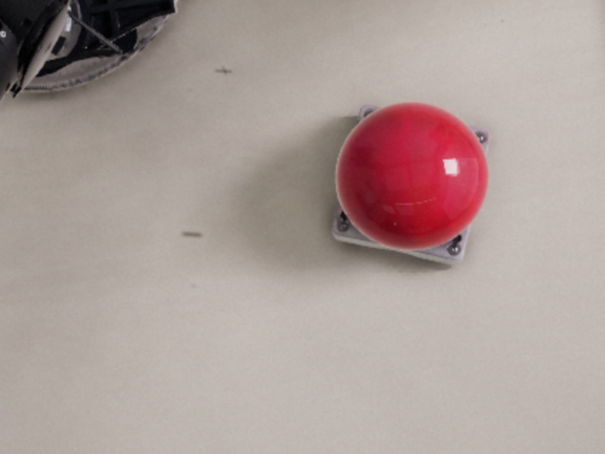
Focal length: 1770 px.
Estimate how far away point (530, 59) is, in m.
1.109
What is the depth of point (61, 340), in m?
1.106
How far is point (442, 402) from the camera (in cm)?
107.4
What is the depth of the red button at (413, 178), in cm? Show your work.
True span ≈ 8.9 cm
Endpoints: (337, 162), (486, 194)
Span in pixels = √((486 − 337)² + (194 − 162)²) = 152 px
Depth = focal length × true span ÷ span in pixels = 1770 × 8.9 ÷ 152 = 103.6 cm
